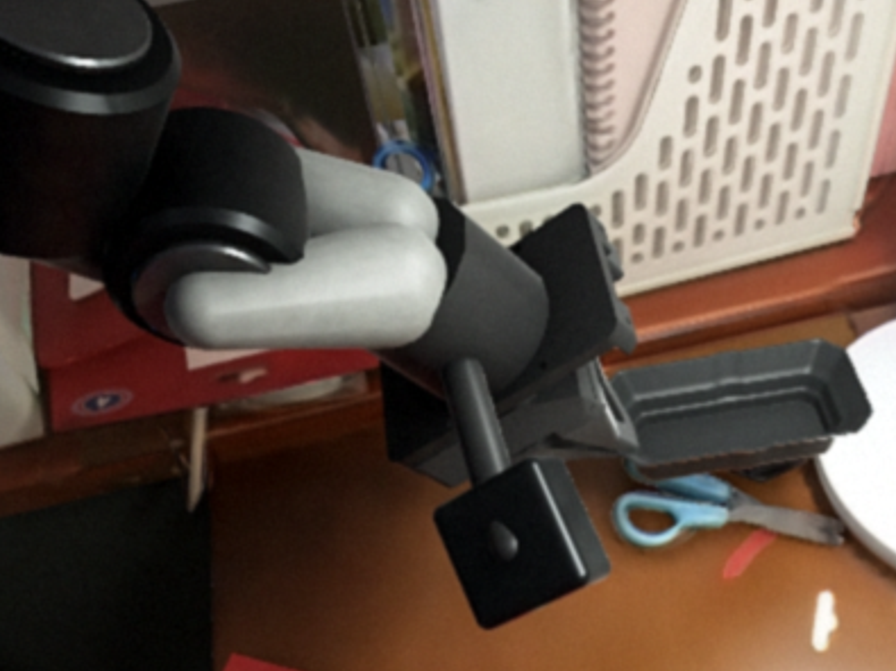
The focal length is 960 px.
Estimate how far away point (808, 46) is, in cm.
45.8
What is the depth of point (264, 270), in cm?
27.1
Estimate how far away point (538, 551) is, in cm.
28.4
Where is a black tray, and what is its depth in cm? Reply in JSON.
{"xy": [790, 402], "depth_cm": 44.2}
